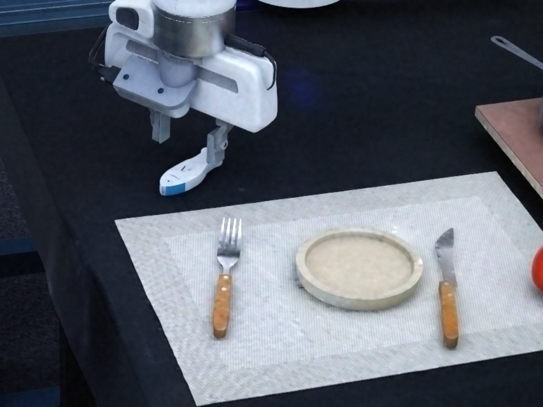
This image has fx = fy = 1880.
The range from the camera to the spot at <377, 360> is 6 ft.
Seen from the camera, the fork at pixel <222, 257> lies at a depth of 6 ft.
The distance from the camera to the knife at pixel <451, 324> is 6 ft.
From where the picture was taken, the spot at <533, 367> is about 6 ft away.
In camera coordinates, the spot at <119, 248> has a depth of 6 ft.
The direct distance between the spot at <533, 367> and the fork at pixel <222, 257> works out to 1 ft.
